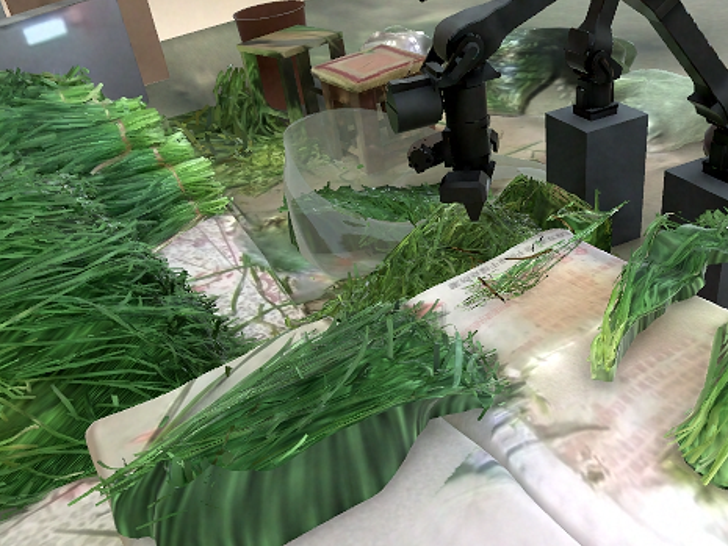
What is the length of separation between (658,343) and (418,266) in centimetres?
52.3

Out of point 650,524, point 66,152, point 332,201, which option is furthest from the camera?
point 66,152

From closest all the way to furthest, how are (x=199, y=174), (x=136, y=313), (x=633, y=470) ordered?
(x=633, y=470) < (x=136, y=313) < (x=199, y=174)

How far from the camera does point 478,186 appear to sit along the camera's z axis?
0.904 m

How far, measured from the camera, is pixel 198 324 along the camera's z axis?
1.240 m

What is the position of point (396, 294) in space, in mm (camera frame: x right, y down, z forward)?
(58, 38, 1236)

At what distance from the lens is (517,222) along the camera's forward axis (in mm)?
1303

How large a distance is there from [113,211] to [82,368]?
0.665 metres

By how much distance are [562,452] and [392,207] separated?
0.986m

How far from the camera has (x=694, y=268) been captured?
0.876 meters

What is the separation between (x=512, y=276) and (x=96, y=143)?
48.27 inches

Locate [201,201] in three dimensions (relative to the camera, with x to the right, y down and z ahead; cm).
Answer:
(-42.7, -18.9, 186.6)

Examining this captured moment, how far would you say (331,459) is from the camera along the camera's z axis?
64.9 centimetres

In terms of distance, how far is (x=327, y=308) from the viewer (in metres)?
1.404

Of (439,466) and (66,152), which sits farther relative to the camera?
(66,152)

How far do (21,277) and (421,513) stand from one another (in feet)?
2.841

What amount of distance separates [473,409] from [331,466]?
0.592ft

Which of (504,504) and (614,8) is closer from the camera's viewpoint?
(504,504)

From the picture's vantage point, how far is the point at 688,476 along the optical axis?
2.100 ft

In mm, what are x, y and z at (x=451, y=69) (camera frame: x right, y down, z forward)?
(108, -251, 872)

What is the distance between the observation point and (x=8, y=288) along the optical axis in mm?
1187

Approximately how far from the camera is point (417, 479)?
2.228ft

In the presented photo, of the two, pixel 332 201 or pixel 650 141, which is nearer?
pixel 332 201
